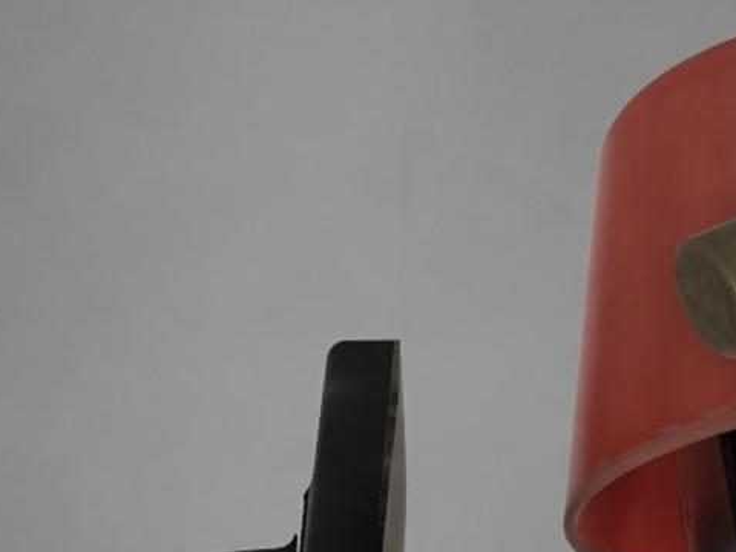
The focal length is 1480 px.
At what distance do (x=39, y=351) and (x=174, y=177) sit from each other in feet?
0.245

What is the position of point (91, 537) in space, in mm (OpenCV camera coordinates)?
(-87, 83, 484)

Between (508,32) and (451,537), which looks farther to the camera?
(508,32)

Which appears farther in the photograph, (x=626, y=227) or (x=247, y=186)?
(x=247, y=186)

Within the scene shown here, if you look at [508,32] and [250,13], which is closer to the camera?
[508,32]

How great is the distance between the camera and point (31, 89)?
0.553m

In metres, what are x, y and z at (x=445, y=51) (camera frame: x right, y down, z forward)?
(0.027, -0.077, 0.506)

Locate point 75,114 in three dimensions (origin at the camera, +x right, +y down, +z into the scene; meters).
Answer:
(-0.106, -0.059, 0.543)

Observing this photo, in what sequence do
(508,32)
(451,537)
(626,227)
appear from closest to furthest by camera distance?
(626,227) → (451,537) → (508,32)

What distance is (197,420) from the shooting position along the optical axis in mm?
486

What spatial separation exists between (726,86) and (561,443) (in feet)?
1.056

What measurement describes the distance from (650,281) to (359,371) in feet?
0.088

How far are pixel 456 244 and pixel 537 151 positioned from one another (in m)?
0.041

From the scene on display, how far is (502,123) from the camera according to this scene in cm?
49.0

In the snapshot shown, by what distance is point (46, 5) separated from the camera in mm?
565

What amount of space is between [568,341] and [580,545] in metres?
0.318

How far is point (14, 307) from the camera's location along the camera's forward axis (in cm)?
52.2

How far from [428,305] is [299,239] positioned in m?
0.052

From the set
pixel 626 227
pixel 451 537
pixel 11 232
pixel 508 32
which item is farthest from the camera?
pixel 11 232

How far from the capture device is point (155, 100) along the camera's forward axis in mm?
535

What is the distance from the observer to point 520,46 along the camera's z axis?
0.497 metres

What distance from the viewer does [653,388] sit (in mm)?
122

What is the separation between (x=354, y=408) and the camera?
12.8cm
